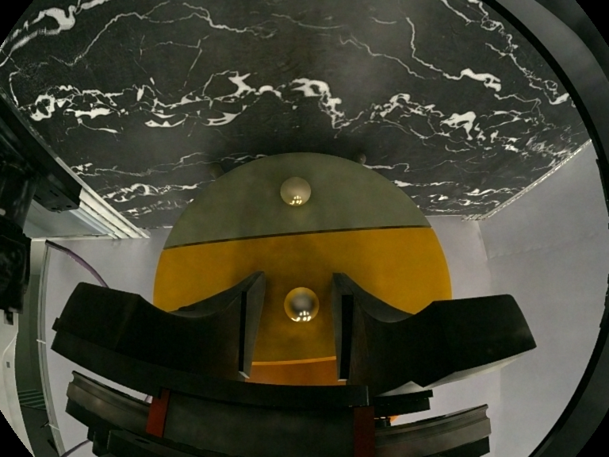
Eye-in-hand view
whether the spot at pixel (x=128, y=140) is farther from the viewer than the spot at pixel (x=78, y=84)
yes
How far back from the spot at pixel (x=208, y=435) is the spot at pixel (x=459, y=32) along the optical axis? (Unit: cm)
7.9 centimetres
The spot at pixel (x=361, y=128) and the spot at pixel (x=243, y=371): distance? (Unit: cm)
20.3 centimetres
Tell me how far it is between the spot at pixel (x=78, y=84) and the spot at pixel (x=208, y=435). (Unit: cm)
21.7 centimetres
